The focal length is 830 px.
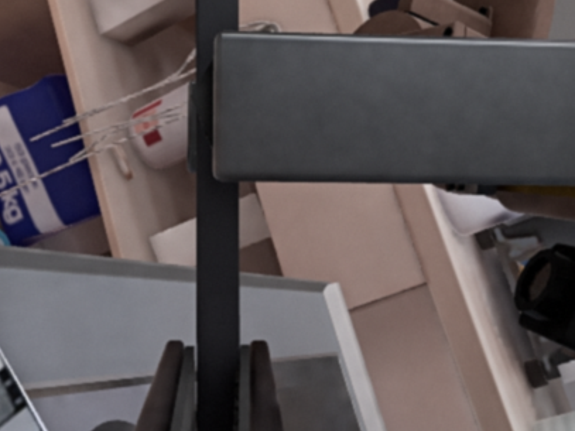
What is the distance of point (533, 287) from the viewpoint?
21.1cm

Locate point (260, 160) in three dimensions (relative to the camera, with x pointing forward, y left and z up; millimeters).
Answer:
(147, 5, 10)

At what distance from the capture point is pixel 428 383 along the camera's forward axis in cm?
103.2

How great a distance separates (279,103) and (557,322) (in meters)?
0.10

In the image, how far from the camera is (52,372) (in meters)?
0.47

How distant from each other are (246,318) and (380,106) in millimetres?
592

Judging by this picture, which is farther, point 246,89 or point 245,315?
point 245,315

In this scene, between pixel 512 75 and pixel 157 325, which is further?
pixel 157 325

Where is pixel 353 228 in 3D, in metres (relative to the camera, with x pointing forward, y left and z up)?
(1.091, -0.086, -0.016)

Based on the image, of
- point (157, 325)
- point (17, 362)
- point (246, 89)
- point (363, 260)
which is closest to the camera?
point (246, 89)

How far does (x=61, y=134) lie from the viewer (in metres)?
1.49

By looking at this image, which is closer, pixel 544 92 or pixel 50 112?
pixel 544 92

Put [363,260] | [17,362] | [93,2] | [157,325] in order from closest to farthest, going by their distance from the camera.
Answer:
[17,362], [157,325], [363,260], [93,2]

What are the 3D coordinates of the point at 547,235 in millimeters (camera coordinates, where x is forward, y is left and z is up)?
(1207, -369, -28)

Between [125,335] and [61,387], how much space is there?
0.08 m

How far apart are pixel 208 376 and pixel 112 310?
1.240ft

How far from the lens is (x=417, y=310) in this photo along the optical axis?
1047mm

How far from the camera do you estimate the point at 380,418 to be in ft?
2.96

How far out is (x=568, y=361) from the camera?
3.865 ft

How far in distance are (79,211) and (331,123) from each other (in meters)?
1.41

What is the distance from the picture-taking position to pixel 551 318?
20.5 cm

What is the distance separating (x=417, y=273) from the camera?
1052 mm

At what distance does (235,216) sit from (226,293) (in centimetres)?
1.7
